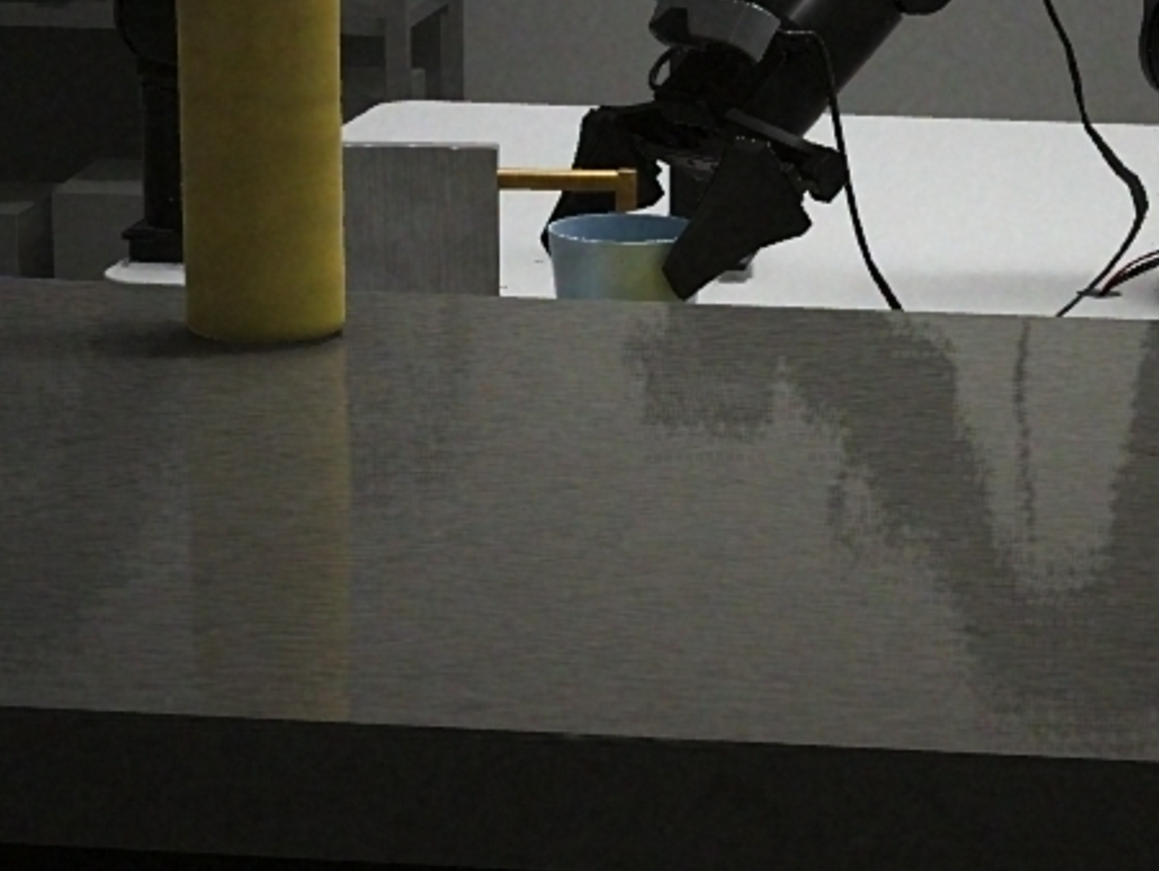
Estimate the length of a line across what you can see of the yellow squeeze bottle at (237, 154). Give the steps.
True span ≈ 6.2 cm
Opposite edges: (180, 156), (342, 153)
Apparent span = √((342 - 180)² + (156 - 153)²) = 162 px
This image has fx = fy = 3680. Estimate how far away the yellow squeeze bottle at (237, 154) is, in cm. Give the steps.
Distance = focal length × true span / apparent span = 3680 × 6.2 / 162 = 140.8 cm
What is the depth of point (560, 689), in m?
0.995
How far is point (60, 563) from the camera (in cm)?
111.2
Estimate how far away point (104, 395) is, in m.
1.334
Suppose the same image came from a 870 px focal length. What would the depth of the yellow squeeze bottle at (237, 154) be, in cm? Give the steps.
Distance = focal length × true span / apparent span = 870 × 6.2 / 162 = 33.3 cm
